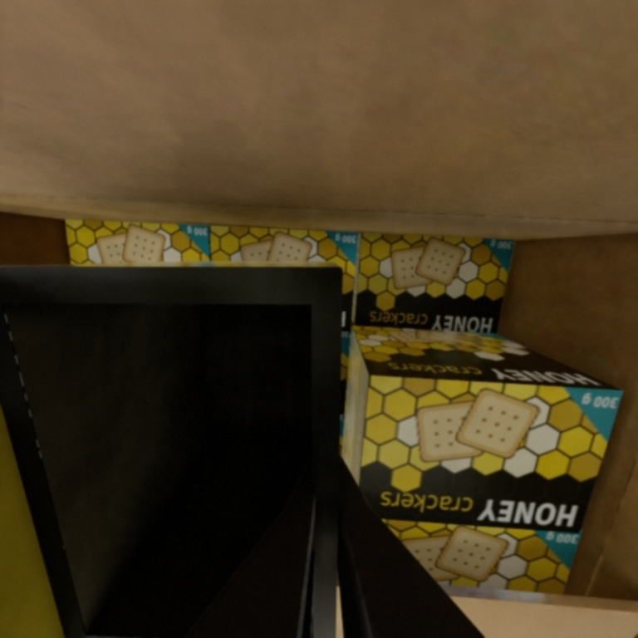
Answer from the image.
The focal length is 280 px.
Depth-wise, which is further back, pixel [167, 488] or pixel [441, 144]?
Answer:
Pixel [167, 488], I'd say.
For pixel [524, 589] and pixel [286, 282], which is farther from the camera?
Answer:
Probably pixel [524, 589].
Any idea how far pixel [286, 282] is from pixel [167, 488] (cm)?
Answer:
Estimated: 15.2 centimeters.
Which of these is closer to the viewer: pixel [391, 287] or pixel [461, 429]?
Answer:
pixel [461, 429]
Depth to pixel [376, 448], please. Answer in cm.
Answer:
It's about 16.7 centimeters away.
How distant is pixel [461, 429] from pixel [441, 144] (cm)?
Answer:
About 15.3 centimeters.
